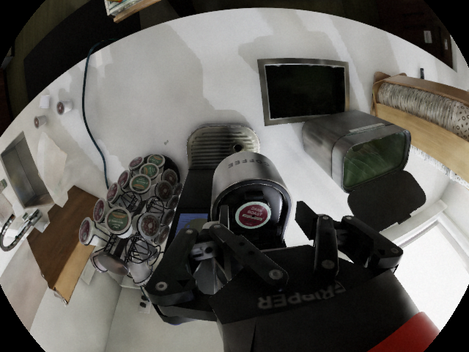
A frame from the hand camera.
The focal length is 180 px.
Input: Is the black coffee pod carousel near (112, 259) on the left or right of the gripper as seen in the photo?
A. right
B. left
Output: B
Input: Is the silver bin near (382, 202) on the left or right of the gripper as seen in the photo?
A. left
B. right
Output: B
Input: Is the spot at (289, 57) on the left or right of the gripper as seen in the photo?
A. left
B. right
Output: B
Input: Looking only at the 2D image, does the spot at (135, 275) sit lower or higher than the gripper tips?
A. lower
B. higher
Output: A
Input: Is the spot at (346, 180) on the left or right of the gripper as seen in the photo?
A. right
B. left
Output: A
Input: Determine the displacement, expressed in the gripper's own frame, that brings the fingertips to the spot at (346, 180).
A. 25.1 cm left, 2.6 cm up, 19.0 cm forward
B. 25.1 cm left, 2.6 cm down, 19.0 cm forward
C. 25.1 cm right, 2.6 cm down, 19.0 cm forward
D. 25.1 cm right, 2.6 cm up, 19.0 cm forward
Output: C
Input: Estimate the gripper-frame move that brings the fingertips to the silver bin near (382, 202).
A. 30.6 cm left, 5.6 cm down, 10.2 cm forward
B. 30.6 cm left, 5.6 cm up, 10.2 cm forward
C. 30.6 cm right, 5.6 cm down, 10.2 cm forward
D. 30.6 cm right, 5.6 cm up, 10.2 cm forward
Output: C
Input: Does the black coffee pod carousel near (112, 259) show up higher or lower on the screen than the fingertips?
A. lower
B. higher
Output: A
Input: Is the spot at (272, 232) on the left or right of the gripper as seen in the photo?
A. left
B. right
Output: B
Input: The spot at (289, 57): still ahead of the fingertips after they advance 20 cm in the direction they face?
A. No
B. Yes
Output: B
